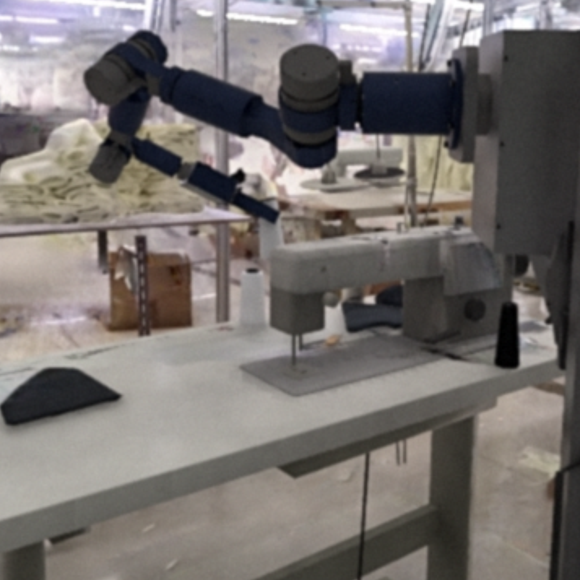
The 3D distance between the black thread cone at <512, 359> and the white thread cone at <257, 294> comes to 0.5 m.
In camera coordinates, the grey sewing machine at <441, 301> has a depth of 1.5 m.
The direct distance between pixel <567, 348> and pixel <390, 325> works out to 0.8 m.
